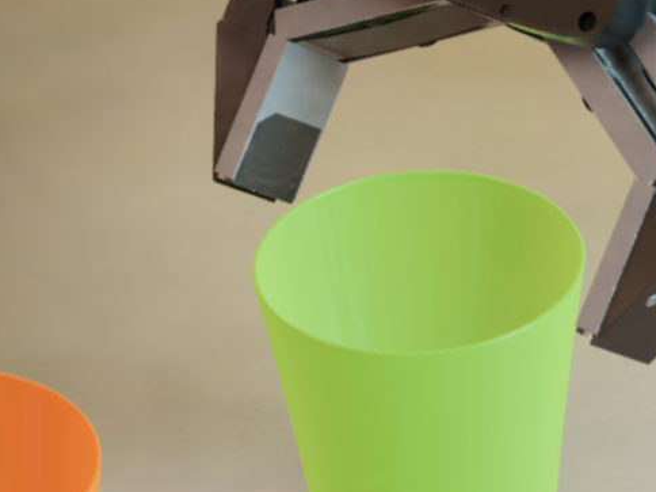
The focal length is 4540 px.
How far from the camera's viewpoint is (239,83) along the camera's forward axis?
1.102 m

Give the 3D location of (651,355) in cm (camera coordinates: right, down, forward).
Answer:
(7.4, 2.5, 105.0)

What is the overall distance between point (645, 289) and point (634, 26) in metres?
0.061

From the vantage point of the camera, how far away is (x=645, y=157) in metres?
1.033

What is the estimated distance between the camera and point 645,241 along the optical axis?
3.376 ft

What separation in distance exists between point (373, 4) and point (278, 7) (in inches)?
1.16

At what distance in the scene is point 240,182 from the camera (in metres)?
1.100

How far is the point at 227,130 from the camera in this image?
1102mm

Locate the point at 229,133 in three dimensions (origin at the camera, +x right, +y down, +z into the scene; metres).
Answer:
(-0.024, -0.027, 1.100)

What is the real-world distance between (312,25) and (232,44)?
24 mm

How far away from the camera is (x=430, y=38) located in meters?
1.099

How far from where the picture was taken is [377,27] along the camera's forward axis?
3.570ft

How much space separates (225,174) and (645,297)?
4.82 inches

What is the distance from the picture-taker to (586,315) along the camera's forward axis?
1033 millimetres
